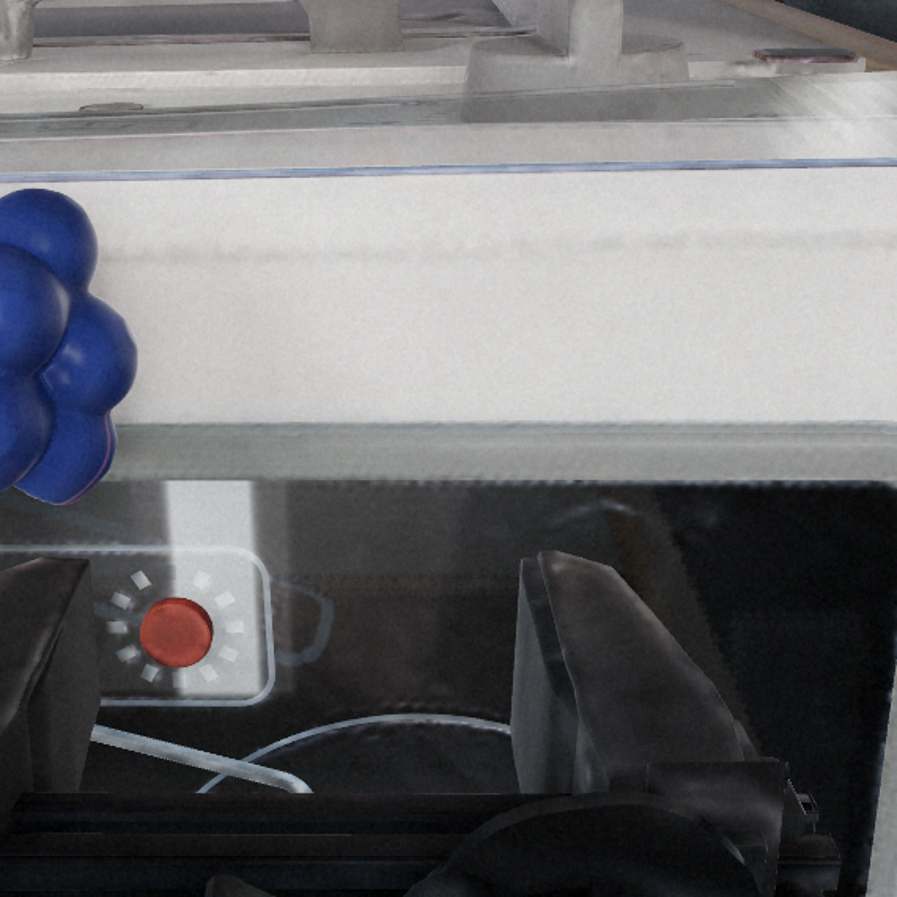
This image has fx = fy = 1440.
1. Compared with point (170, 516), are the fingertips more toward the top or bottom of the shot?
bottom
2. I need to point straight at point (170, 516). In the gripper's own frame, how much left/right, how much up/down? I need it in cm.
left by 2.0 centimetres, down by 1.1 centimetres
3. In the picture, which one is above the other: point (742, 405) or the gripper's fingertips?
point (742, 405)
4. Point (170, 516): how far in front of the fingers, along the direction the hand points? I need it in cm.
5.4 centimetres
